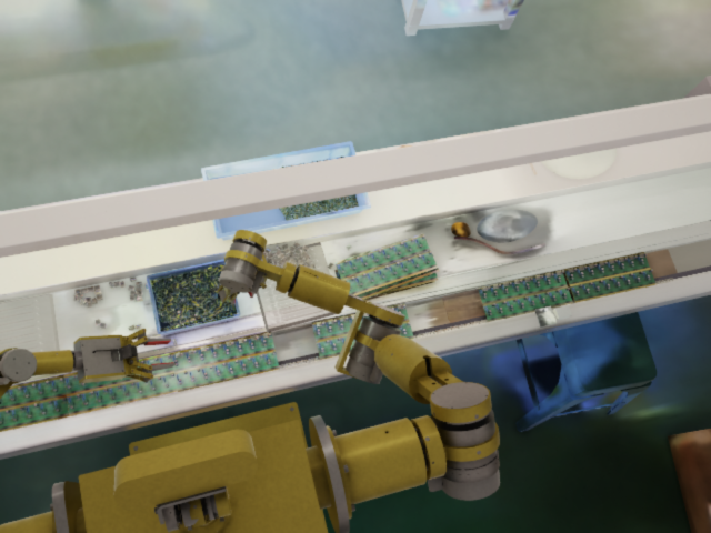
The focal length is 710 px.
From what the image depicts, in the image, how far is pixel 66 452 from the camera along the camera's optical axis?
2276 mm

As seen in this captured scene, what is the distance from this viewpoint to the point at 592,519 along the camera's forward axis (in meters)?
2.429

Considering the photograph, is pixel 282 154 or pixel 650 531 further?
pixel 650 531

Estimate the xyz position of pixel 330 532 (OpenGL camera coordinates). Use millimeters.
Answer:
(-81, -866, -2304)

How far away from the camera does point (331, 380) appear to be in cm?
174.8

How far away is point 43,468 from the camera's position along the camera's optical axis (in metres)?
2.253

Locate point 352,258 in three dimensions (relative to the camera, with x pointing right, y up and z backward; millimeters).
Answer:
(-7, 21, -1770)

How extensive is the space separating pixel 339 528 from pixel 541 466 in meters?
1.647

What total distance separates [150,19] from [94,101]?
427 millimetres

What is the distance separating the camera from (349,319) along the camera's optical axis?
1776 mm

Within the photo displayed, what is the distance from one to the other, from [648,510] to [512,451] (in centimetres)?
51.3

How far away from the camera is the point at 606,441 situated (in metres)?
2.523

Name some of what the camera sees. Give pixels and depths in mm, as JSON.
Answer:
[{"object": "green circuit panel", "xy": [242, 365], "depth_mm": 1692}, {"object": "conveyor", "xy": [682, 258], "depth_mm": 1986}, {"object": "green circuit board", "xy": [492, 297], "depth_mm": 1845}, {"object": "blue stool", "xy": [583, 353], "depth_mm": 2149}]

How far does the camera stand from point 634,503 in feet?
8.088

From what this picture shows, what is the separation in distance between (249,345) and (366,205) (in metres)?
0.492

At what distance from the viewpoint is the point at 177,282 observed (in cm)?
171.3

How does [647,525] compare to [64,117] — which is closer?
[647,525]

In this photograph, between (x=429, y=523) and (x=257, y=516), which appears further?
(x=429, y=523)
